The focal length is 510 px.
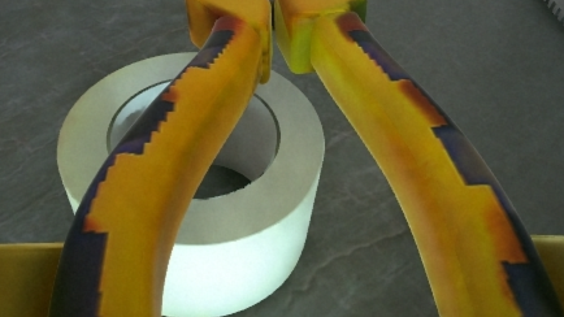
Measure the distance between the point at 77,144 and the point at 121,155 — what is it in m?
0.061

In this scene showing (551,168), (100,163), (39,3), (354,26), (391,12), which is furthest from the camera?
(391,12)

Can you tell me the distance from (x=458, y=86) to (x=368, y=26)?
1.97 inches

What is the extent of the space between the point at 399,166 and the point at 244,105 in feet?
0.106

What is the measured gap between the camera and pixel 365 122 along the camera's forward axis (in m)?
0.082

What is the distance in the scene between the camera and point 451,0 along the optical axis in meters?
0.254

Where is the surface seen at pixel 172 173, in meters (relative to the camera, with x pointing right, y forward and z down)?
(-0.015, 0.067, 0.002)

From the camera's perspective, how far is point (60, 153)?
11.9cm

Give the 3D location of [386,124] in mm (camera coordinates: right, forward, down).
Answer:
(15, 76, -5)

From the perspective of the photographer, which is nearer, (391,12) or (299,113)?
(299,113)

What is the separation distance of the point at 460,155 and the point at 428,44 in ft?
0.567

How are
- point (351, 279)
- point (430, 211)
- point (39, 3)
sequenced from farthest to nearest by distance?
point (39, 3)
point (351, 279)
point (430, 211)

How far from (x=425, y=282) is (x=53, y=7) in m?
0.186

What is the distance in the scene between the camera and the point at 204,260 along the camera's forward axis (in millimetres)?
110

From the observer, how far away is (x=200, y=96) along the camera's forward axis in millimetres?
78

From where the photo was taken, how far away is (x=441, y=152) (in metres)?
0.067

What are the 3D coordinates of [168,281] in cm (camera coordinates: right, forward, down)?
(-2.6, 11.7, 2.8)

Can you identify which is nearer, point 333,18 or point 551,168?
point 333,18

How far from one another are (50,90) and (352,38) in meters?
0.135

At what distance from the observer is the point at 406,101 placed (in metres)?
0.076

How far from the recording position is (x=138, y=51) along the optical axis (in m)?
0.204

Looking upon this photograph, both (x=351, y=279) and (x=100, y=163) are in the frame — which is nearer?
(x=100, y=163)

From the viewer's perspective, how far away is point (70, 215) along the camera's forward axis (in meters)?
0.150
